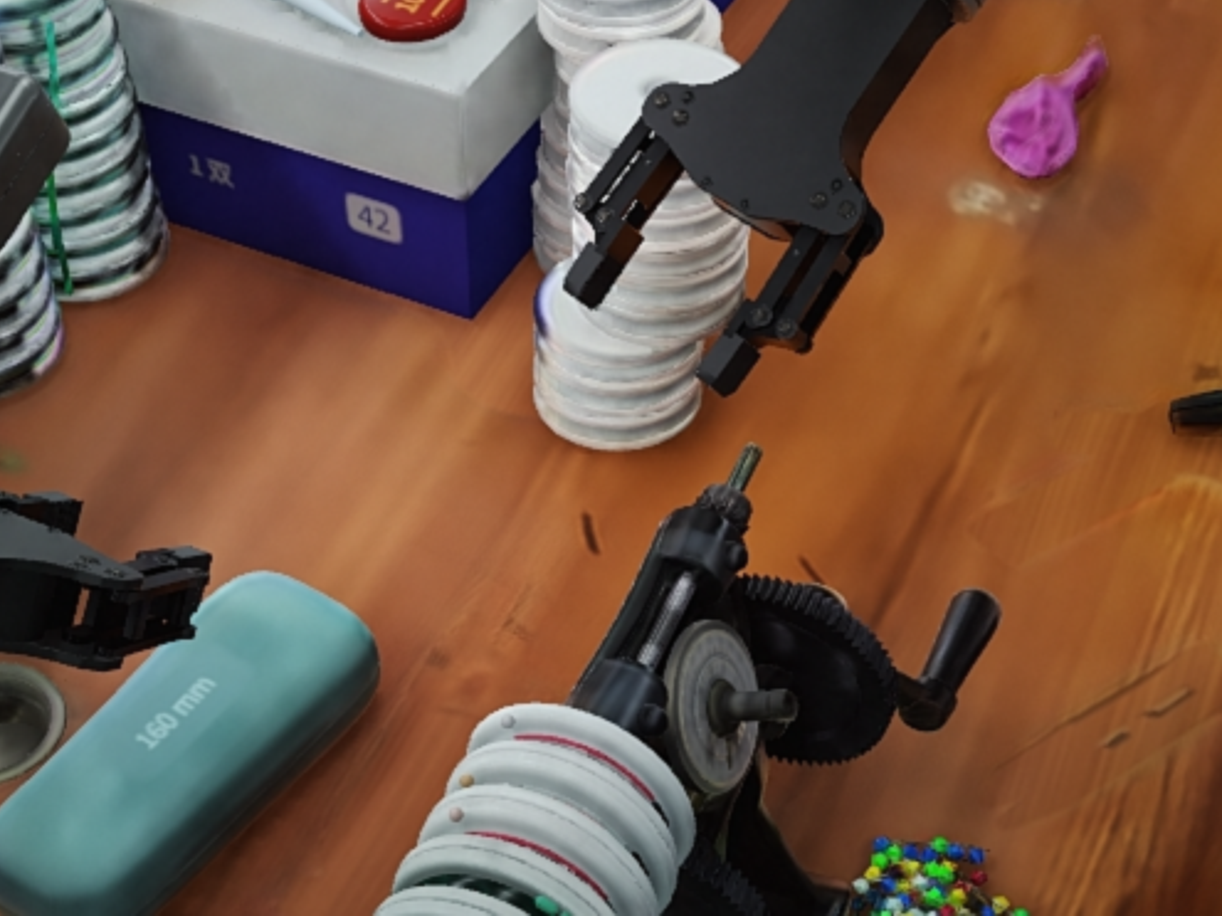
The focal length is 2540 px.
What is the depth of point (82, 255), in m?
1.076
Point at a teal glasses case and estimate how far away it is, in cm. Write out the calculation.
Pixel: (198, 764)
Endpoints: (111, 698), (244, 831)
Span in pixels = sqrt((244 - 111)^2 + (831 - 698)^2) = 188 px
Physical span ≈ 6.5 cm
Distance from the camera = focal length * physical span / span in pixels = 2540 * 6.5 / 188 = 87.8 cm
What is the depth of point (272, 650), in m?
0.886
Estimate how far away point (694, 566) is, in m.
0.739
